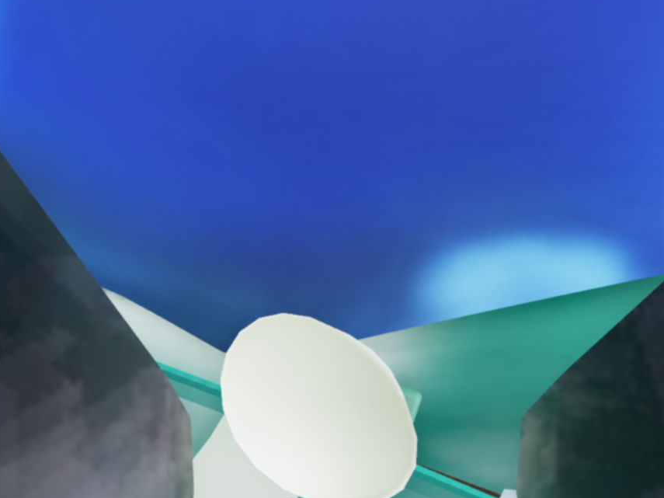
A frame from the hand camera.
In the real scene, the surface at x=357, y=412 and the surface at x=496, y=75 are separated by 0.075 m, point to point.
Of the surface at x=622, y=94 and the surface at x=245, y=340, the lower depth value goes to the surface at x=245, y=340.
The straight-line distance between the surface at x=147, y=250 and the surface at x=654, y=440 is 0.104 m.
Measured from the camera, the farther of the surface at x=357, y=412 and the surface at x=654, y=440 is the surface at x=357, y=412.
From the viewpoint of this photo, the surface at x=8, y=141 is 0.150 m away.
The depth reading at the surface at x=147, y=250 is 0.147 m.
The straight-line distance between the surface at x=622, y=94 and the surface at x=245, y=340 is 0.087 m.
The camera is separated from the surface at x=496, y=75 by 0.149 m.
